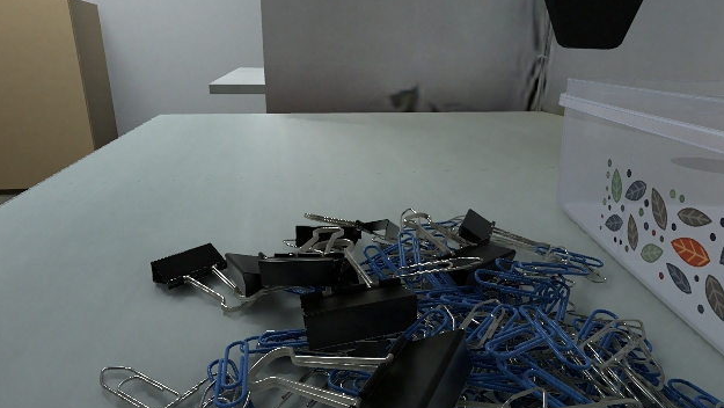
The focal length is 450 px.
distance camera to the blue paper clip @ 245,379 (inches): 4.4
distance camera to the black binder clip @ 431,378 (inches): 3.6
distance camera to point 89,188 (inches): 11.6
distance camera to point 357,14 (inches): 25.7
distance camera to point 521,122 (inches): 24.6
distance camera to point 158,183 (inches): 12.1
